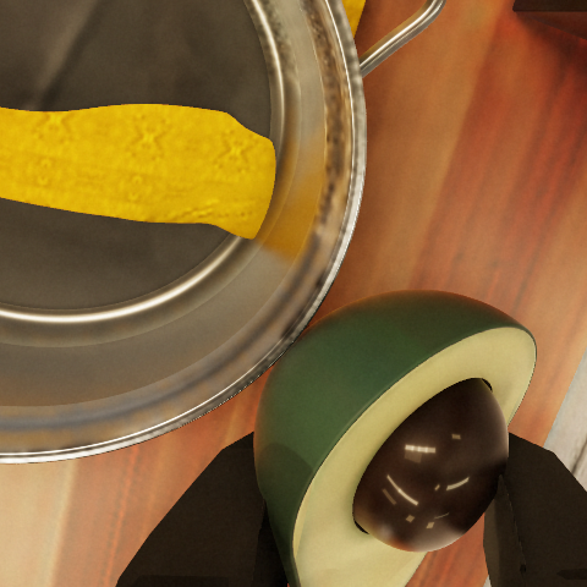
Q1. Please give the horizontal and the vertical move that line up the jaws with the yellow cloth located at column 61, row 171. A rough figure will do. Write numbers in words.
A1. Left: six centimetres, up: six centimetres.

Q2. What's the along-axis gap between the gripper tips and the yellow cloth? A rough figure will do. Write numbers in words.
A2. One centimetre.

